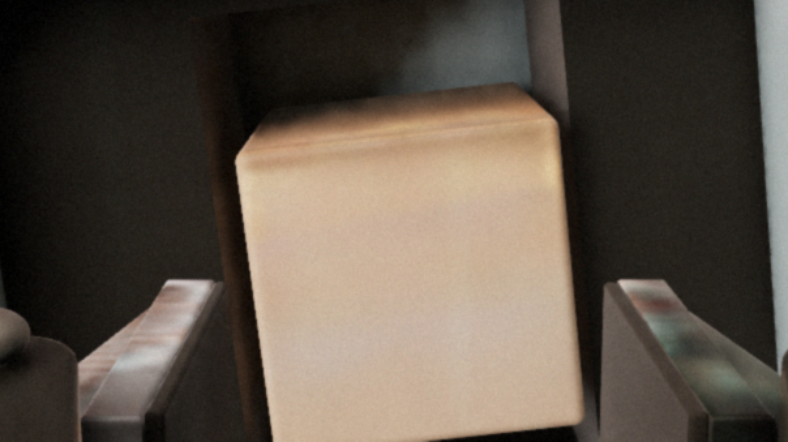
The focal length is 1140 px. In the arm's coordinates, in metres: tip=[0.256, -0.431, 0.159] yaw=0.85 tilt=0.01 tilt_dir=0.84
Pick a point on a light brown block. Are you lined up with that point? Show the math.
Light brown block: pixel (435, 252)
Going straight down, the gripper lands at: (402, 210)
Error right in the picture ~ 0.005 m
Error up in the picture ~ -0.007 m
Picture right, in the arm's axes = (cos(yaw), sin(yaw)) = (cos(0.85), sin(0.85)) = (0.660, 0.751)
Picture up, in the arm's axes = (-sin(yaw), cos(yaw)) = (-0.751, 0.660)
Move = error right * picture right + error up * picture up = 0.005 * (0.660, 0.751) + (-0.007) * (-0.751, 0.660) = (0.009, -0.001) m
New position = tip + move = (0.256, -0.431) + (0.009, -0.001) = (0.265, -0.432) m
Length of the move = sqrt(0.009**2 + (-0.001)**2) = 0.009 m
Lined up (within 0.02 m)? 0.009 < 0.02, so yes
